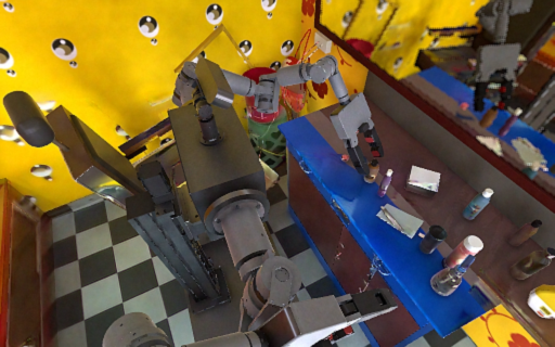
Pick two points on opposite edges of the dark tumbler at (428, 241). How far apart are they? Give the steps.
Actual size ≈ 12.2 cm
Opposite edges: (420, 250), (443, 227)
Size in pixels = sqrt((443 - 420)^2 + (250 - 227)^2) = 33 px
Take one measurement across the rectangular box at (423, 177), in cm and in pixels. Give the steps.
Actual size ≈ 11.3 cm
Opposite edges: (419, 194), (426, 169)
Size in pixels = sqrt((426 - 419)^2 + (194 - 169)^2) = 26 px
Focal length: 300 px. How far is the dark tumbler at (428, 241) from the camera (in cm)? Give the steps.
Depth = focal length * actual size / size in pixels = 300 * 12.2 / 33 = 110.9 cm
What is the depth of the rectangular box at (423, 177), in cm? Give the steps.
Depth = focal length * actual size / size in pixels = 300 * 11.3 / 26 = 130.4 cm
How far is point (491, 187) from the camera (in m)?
1.215
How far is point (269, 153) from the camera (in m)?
2.392
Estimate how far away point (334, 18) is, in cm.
171.6
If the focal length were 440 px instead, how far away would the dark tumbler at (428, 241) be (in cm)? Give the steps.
Depth = focal length * actual size / size in pixels = 440 * 12.2 / 33 = 162.7 cm
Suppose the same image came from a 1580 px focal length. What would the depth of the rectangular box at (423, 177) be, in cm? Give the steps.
Depth = focal length * actual size / size in pixels = 1580 * 11.3 / 26 = 686.7 cm
